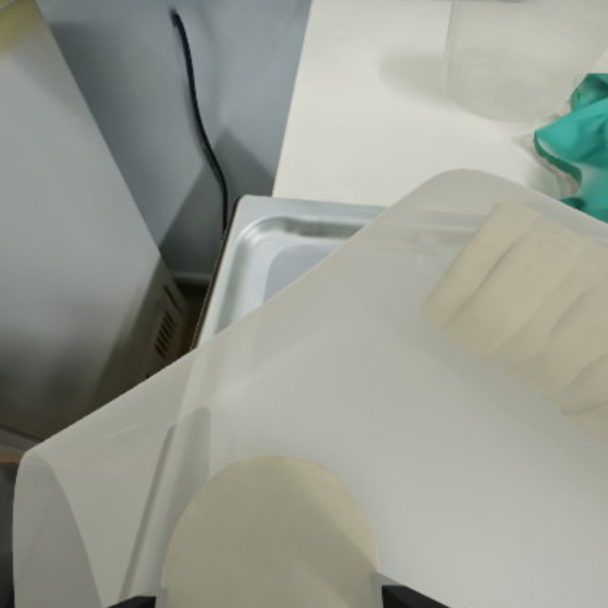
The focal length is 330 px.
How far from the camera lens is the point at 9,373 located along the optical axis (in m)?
0.45

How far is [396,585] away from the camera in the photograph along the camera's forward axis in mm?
62

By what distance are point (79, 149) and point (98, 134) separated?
0.07m

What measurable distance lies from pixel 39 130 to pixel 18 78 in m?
0.06

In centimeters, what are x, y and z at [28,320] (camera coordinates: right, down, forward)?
(-40.7, 2.7, 48.3)

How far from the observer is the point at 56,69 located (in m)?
0.54

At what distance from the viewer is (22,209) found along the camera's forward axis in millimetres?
475

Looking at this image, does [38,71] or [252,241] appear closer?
[252,241]

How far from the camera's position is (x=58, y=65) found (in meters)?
0.54

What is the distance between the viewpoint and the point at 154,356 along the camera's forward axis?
900mm

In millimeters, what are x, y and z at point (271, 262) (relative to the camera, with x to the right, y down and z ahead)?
(-17, -20, 169)

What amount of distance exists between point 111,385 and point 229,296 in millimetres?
695

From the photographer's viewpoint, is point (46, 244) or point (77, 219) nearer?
point (46, 244)

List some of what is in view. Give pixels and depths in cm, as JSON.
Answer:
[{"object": "clear container", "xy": [552, 35], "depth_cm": 20.3}]

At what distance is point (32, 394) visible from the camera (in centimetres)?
49.0

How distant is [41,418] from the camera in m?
0.51

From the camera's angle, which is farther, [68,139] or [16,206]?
[68,139]

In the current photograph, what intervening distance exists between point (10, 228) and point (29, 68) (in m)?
0.23
